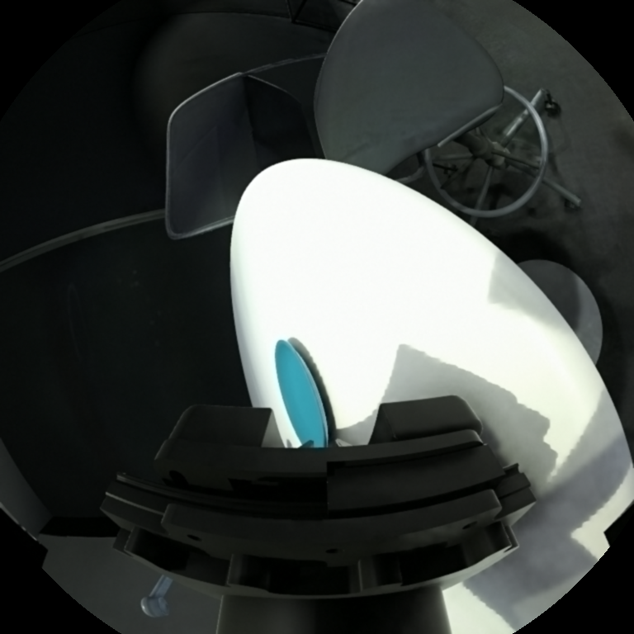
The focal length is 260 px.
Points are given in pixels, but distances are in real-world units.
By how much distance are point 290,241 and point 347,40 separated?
637 mm

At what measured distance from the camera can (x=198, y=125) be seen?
48.5cm

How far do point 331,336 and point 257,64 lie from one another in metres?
1.71

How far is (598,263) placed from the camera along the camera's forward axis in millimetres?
497

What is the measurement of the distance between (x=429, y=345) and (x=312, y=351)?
0.322 ft

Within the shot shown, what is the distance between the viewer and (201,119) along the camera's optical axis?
48.3cm

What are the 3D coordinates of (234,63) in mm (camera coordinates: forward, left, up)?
(890, 466, 1439)

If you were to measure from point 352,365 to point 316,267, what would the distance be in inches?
2.06

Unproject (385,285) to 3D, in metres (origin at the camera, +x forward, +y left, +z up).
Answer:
(0.083, -0.023, 0.011)

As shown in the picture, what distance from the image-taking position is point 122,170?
758 mm

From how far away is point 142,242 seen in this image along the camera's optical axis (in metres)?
0.84

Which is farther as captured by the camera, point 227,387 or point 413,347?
point 227,387

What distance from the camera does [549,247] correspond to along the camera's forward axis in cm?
67.8

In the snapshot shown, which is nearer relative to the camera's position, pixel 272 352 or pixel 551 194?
pixel 272 352

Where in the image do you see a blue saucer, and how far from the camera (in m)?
(299, 377), 0.190 m

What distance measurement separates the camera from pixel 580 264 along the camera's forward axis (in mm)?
567

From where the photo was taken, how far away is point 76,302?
741 millimetres

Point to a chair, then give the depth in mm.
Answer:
(409, 49), 252 mm

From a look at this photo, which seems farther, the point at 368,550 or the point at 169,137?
the point at 169,137
